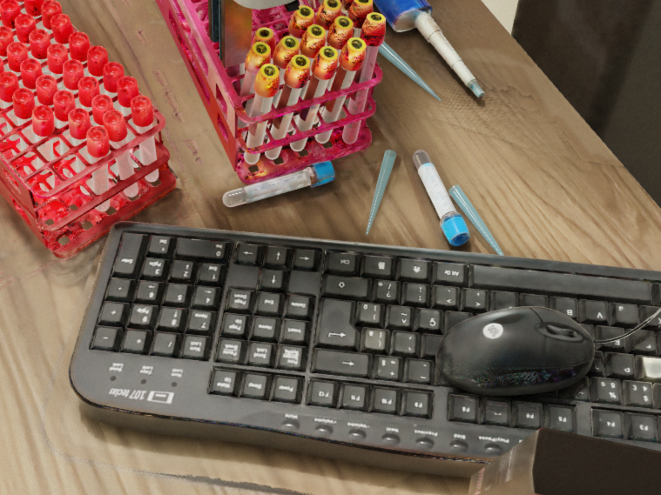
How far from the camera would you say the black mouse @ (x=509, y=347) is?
roughly 61 cm
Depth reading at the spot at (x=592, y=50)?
roughly 82 cm
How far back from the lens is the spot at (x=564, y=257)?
roughly 72 cm
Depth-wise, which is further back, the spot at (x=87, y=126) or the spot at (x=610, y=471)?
the spot at (x=87, y=126)
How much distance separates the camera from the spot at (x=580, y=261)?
roughly 72 cm
